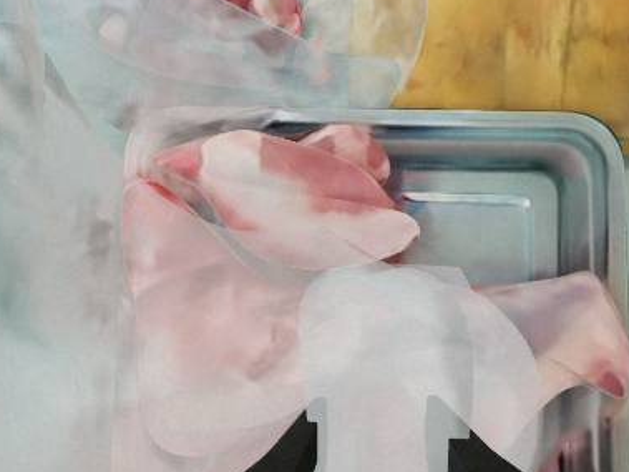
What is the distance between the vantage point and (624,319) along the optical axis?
0.217 m

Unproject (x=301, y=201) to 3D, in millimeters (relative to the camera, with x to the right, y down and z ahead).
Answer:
(-5, -17, 238)

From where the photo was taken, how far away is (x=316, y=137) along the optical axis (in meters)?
0.262

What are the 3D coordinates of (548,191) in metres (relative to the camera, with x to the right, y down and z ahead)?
(0.166, -0.030, 0.274)

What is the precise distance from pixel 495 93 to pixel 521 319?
0.486 ft

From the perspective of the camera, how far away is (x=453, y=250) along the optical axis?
0.894ft

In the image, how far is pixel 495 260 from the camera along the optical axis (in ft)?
0.877

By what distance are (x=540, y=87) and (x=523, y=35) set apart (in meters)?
0.036

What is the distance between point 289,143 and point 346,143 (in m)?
0.036

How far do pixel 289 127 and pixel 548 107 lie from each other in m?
0.168

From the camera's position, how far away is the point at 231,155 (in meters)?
0.245

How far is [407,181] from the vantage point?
0.289m

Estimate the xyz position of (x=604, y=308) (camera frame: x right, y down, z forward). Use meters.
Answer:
(0.172, 0.043, 0.215)

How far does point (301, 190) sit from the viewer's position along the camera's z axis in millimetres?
241

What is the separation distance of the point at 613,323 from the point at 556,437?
91 millimetres

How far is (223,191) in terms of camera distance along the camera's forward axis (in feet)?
0.792

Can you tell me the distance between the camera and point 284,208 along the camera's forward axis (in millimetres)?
237

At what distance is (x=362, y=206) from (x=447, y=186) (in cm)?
8.3
